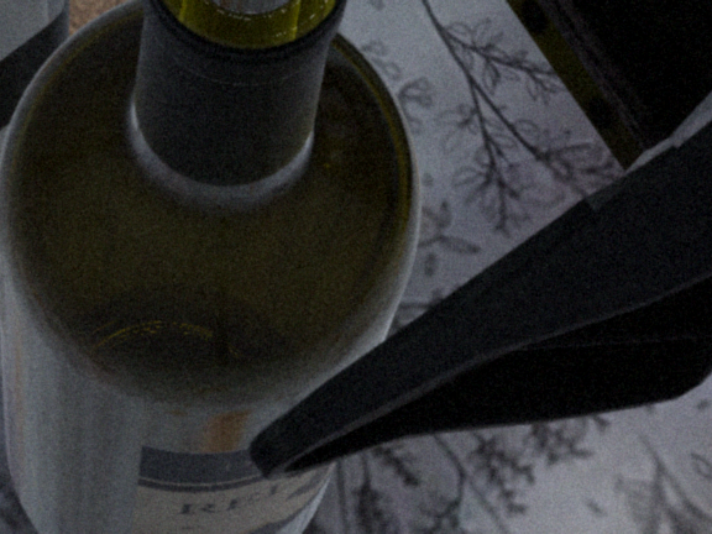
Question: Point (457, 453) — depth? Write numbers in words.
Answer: seven hundred eighteen millimetres

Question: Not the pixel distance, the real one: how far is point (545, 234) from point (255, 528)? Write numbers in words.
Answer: one hundred ninety-five millimetres

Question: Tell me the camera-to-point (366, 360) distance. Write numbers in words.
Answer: four hundred sixty-nine millimetres

